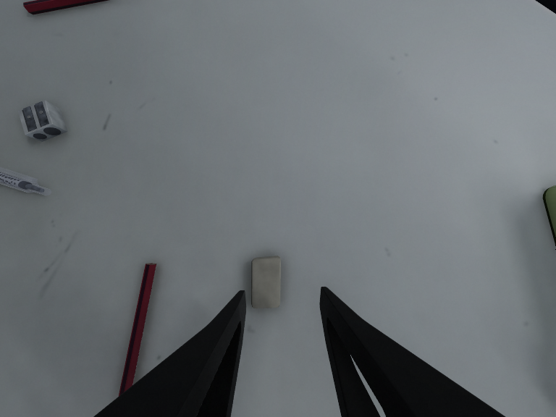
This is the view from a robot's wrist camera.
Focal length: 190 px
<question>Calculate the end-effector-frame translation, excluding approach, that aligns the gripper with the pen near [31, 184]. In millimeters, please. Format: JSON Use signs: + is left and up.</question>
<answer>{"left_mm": 211, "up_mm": 49}</answer>
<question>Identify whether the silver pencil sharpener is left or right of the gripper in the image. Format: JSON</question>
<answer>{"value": "left"}</answer>
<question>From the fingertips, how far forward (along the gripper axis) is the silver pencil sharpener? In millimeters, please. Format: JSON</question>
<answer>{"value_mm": 94}</answer>
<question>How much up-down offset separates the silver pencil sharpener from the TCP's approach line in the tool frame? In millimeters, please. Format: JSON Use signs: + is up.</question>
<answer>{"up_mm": 96}</answer>
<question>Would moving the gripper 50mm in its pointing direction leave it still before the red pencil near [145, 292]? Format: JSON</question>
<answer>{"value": false}</answer>
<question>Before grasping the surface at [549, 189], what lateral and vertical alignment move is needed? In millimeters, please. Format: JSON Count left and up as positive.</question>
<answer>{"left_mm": -234, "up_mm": 44}</answer>
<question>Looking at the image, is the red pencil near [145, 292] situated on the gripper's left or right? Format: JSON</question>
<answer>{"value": "left"}</answer>
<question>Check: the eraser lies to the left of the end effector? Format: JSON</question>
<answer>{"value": true}</answer>
